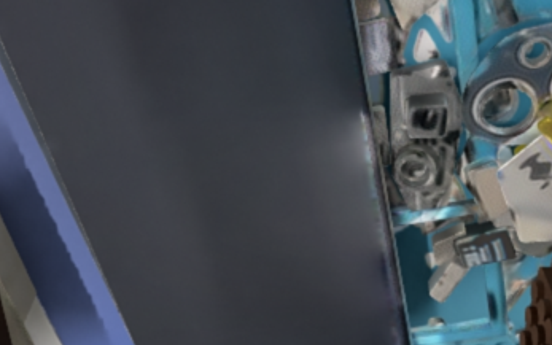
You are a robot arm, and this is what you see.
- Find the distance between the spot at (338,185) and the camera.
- Somewhere near 18.8 centimetres.
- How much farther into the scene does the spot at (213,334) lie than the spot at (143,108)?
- by 3.6 centimetres
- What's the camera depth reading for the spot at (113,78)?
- 17.9 centimetres, roughly.
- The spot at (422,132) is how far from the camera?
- Somewhere near 19.7 centimetres.
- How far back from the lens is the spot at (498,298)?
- That's 23.4 centimetres.
